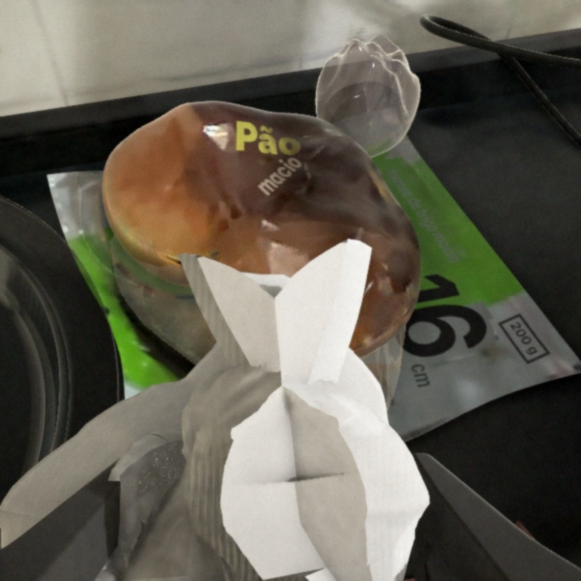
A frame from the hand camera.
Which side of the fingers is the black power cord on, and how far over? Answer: Right: 0.092m
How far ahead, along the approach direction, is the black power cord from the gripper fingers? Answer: 0.286m
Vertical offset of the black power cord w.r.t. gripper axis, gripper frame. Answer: Up: 0.063m
